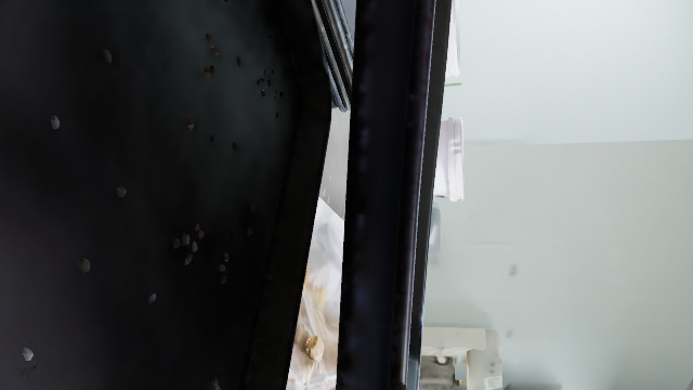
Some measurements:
Depth reading at the black baking tray seen at column 395, row 182?
1) 9.4 centimetres
2) 20.5 centimetres
3) 4.3 centimetres
Answer: 2)
Depth reading at point column 406, row 148?
1) 8.1 centimetres
2) 19.6 centimetres
3) 12.6 centimetres
4) 30.5 centimetres
Answer: 2)
Depth reading at point column 277, row 314?
1) 82.4 centimetres
2) 42.0 centimetres
Answer: 2)
Depth reading at point column 363, row 165?
1) 12.2 centimetres
2) 20.9 centimetres
3) 7.1 centimetres
4) 4.1 centimetres
Answer: 2)
Depth reading at point column 366, row 375?
1) 5.5 centimetres
2) 22.2 centimetres
3) 11.0 centimetres
Answer: 2)
Depth reading at point column 209, row 283?
1) 15.9 centimetres
2) 75.4 centimetres
3) 34.6 centimetres
Answer: 3)
How far do you reckon the black baking tray seen at column 395, row 182 is from point column 284, row 57?
1) 31.3 centimetres
2) 10.3 centimetres
3) 18.0 centimetres
Answer: 1)
